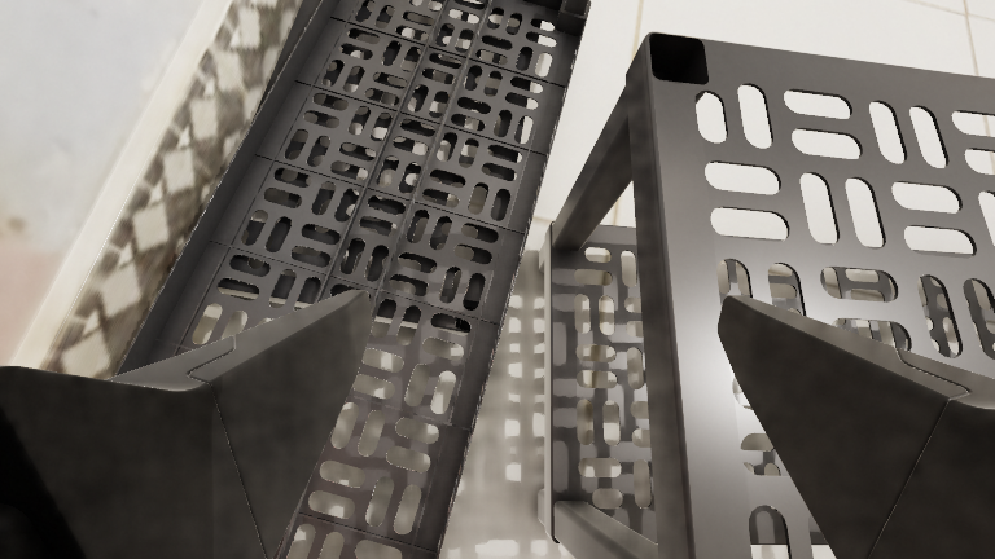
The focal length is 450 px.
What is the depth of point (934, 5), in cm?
54.5
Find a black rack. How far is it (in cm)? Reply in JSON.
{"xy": [701, 449], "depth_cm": 12.9}
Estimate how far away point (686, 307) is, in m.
0.142
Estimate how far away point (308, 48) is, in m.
0.374
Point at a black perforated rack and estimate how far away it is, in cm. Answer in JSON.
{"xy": [337, 17], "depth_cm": 39.3}
